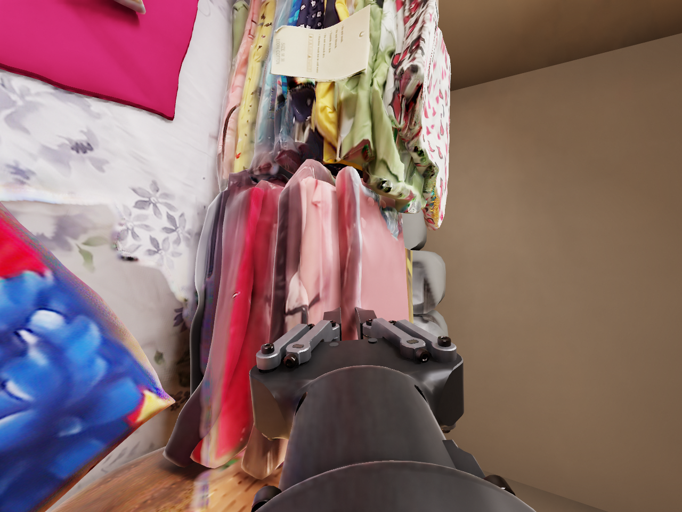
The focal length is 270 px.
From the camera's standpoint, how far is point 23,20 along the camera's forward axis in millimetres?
199

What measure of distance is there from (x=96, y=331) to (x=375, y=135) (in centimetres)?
25.2

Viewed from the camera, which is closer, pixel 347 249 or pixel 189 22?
pixel 347 249

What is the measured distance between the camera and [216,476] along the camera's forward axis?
0.746ft

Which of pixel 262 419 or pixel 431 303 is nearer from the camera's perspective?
pixel 262 419

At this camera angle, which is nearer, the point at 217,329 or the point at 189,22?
the point at 217,329

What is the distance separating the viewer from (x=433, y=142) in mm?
403

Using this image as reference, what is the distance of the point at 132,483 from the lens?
0.223m

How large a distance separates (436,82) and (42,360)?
500 mm

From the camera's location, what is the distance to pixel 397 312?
358mm

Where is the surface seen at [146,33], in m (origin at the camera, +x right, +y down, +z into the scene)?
(-0.197, -0.225, 0.272)

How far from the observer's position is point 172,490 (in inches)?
8.35

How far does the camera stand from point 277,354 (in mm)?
115

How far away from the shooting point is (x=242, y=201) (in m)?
0.254

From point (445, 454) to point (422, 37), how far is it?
303 mm

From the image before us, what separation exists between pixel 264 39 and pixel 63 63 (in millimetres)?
239

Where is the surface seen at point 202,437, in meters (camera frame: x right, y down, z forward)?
(-0.115, 0.150, 0.222)

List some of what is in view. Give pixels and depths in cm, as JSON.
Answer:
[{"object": "folded clothes", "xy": [290, 293], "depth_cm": 21.1}, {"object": "folded heart print garment", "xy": [429, 126], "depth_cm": 40.3}, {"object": "pink packet", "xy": [317, 272], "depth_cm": 21.5}]
